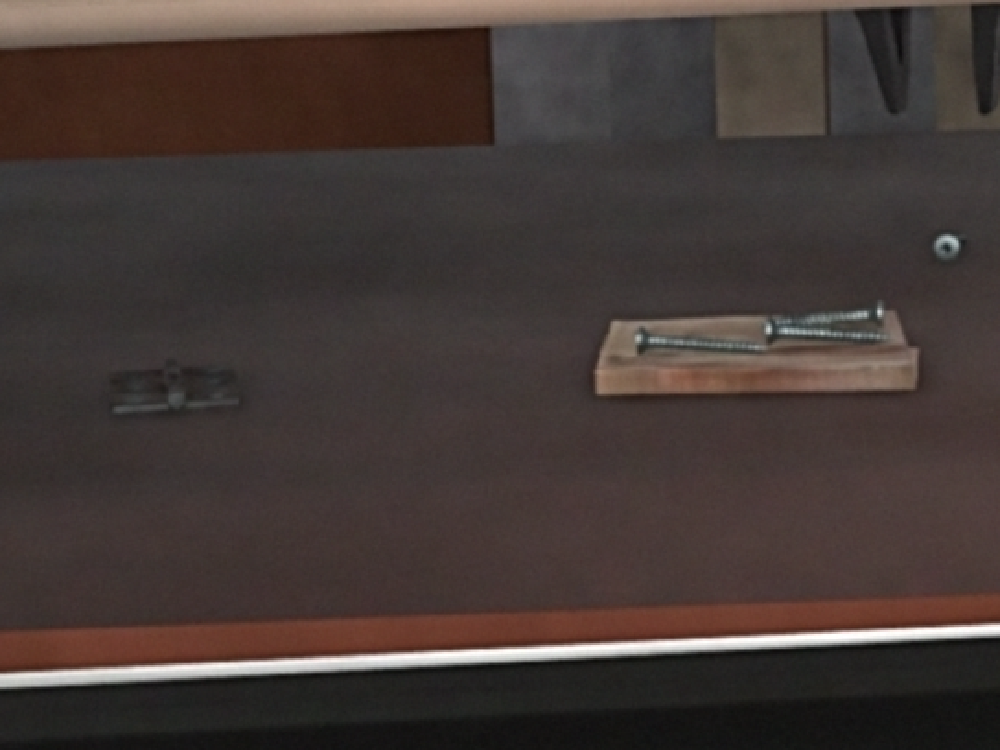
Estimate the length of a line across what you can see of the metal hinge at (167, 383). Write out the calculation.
Real span ≈ 3.3 cm
Edges: (110, 388), (237, 379)
Apparent span = sqrt((237 - 110)^2 + (388 - 379)^2) = 127 px
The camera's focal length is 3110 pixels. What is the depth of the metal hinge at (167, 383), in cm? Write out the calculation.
Depth = focal length * real span / apparent span = 3110 * 3.3 / 127 = 80.8 cm
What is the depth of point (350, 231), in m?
1.08
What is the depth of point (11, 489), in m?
0.72
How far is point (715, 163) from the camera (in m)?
1.22
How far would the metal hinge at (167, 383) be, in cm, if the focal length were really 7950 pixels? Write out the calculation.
Depth = focal length * real span / apparent span = 7950 * 3.3 / 127 = 206.6 cm
